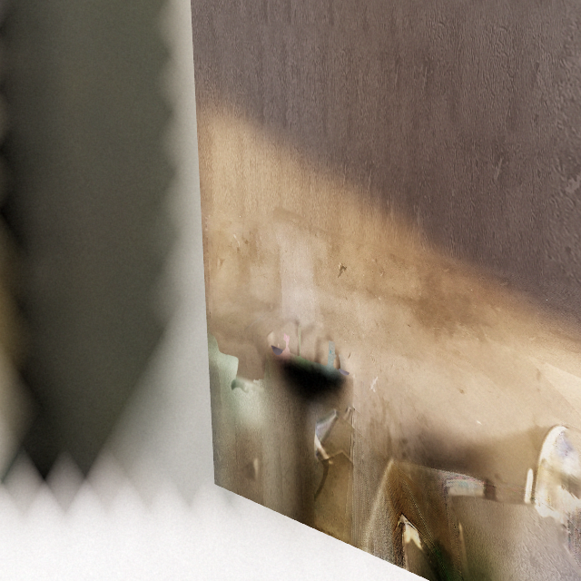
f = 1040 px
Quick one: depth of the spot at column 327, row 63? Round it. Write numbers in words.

three hundred eighty-nine centimetres

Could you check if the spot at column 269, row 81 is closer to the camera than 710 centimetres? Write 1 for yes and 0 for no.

1

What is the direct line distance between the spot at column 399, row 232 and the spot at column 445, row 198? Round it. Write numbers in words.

twenty-five centimetres

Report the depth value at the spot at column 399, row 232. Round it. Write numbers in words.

three hundred ninety centimetres

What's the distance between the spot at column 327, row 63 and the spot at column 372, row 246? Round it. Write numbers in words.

seventy-two centimetres

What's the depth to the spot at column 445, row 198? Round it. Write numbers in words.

three hundred seventy-three centimetres

